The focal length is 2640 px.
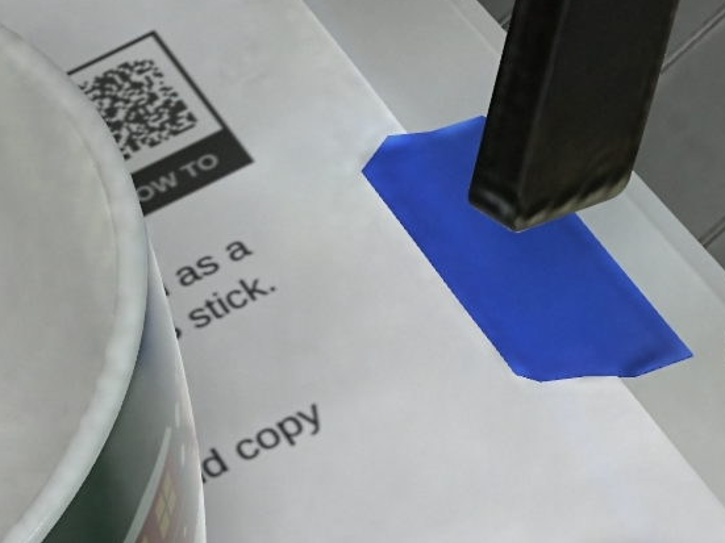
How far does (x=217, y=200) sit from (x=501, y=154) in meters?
0.141

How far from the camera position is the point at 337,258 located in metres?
0.415

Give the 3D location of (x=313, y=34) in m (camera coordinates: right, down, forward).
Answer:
(-0.008, -0.040, 0.445)

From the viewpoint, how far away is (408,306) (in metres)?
0.407

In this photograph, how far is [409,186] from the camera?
422 millimetres

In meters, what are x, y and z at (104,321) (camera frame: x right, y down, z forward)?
(-0.034, 0.007, 0.353)

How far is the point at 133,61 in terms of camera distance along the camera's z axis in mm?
448

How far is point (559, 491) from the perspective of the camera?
38.2 centimetres

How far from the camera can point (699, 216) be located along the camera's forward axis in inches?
20.46

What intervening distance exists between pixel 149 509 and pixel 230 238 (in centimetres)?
12.2

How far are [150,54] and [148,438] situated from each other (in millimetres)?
160

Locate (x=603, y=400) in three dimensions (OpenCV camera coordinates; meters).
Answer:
(0.035, 0.019, 0.391)

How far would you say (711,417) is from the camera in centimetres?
38.7

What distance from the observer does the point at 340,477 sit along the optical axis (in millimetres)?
388

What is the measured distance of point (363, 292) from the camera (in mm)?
410

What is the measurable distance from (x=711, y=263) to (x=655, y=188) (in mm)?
118

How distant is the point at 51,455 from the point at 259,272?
0.181ft
